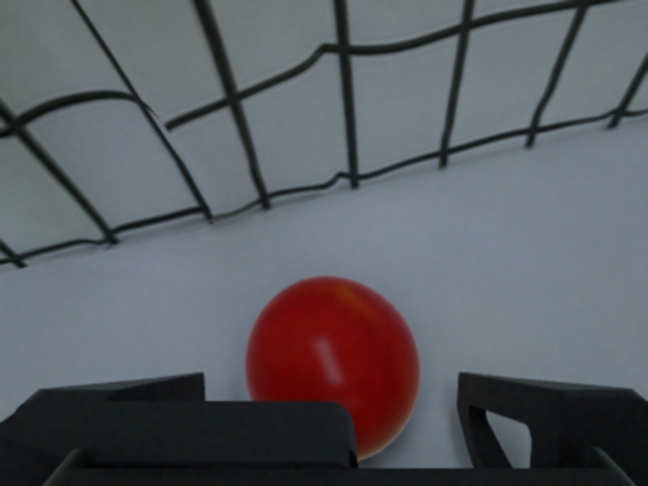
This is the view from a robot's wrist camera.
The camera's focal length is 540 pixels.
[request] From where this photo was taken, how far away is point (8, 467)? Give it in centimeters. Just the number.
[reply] 10.4
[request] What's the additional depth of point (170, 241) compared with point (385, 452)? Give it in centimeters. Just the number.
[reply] 5.8
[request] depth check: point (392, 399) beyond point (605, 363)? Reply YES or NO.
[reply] NO
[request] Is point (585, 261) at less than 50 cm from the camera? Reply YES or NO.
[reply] YES
